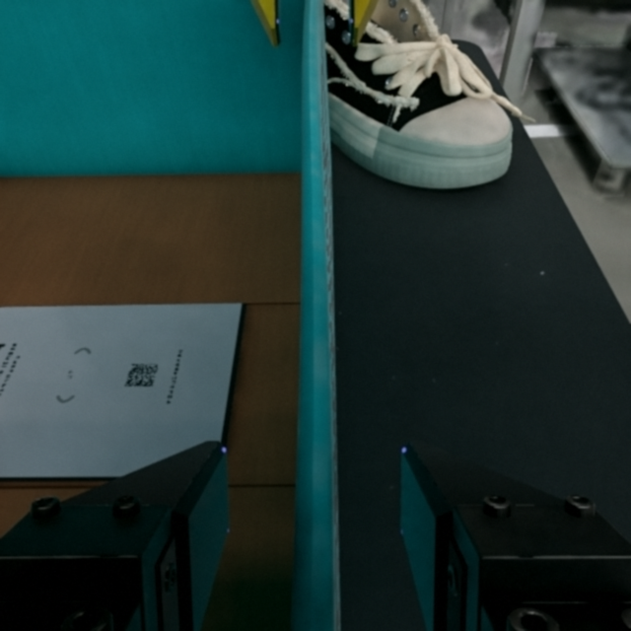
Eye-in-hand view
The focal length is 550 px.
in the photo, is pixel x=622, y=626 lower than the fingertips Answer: Yes.
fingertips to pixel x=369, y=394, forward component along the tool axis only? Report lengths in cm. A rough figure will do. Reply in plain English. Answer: The forward offset of pixel x=369, y=394 from the gripper's fingertips along the approach axis is 17 cm.
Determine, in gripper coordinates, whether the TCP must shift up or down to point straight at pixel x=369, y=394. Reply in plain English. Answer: In the tool frame, the vertical direction toward pixel x=369, y=394 is down.
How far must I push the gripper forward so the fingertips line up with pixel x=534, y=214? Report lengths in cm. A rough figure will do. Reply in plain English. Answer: Measured along the approach axis, the fingertips are short of pixel x=534, y=214 by 29 cm.
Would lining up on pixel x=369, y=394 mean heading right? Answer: Yes
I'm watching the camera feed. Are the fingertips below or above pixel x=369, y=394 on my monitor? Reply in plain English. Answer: In the picture, the fingertips are below pixel x=369, y=394.
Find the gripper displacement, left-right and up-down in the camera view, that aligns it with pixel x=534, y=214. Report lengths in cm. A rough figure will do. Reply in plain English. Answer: You point straight at pixel x=534, y=214 after moving 15 cm right and 7 cm up.
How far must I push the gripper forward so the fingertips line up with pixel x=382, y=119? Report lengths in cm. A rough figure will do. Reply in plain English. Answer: The fingertips would come level with pixel x=382, y=119 after a forward move of 31 cm.
